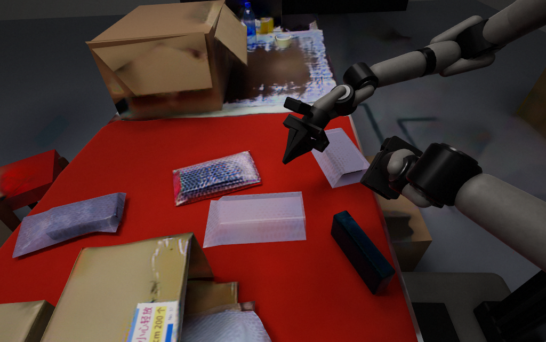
Input: So how much further back is the brown carton at [153, 57] than the bubble wrap bag at [264, 224], then? Measure in centimeters. Digits only.
Output: 27.1
Input: So how far away from us is the spot at pixel [508, 42] in this picture? Measure in centimeters. Digits only.
Output: 57.8
Input: what is distance of the spot at pixel [355, 266] to the camera
Measure in centimeters. Digits only.
Output: 56.0
Input: Depth of the water bottle at [247, 17] from the viewer? Measure in centimeters. Digits only.
Output: 146.9
Input: Quick one: the spot at pixel [299, 127] nearer the lens than the dark rectangular block at [359, 258]?
Output: no
Input: Distance of the spot at pixel [155, 74] from camera < 200 cm?
Output: yes
Input: Does the spot at pixel [459, 288] fall at a range of less than 300 cm from the camera?
Output: yes
